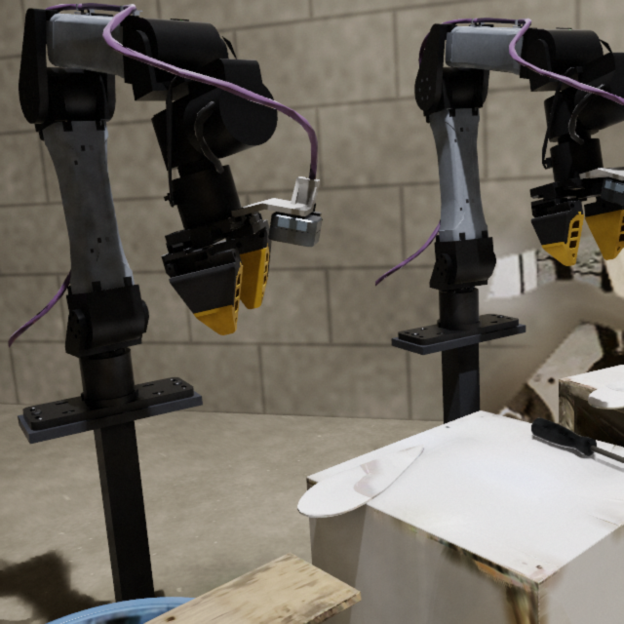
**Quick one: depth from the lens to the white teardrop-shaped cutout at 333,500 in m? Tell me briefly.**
0.777 metres from the camera.

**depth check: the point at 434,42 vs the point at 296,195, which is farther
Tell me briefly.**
Looks like the point at 434,42.

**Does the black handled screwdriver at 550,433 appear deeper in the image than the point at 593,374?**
Nope

